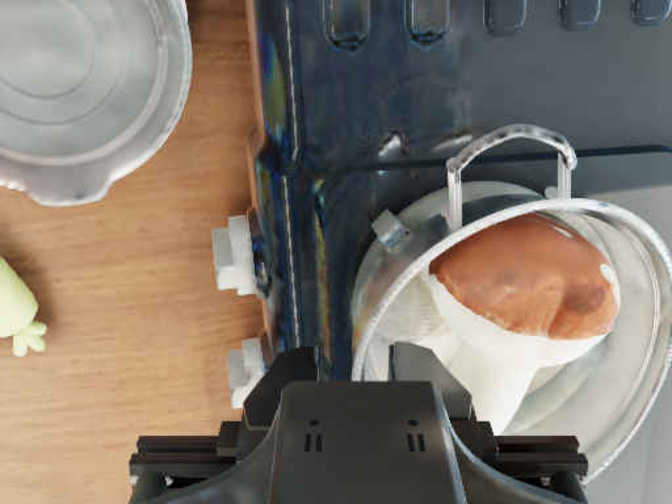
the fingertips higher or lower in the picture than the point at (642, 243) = lower
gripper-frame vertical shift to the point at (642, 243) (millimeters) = up 33
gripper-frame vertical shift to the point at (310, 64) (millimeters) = up 79
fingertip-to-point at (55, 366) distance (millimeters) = 133
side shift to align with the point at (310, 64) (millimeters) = left 12
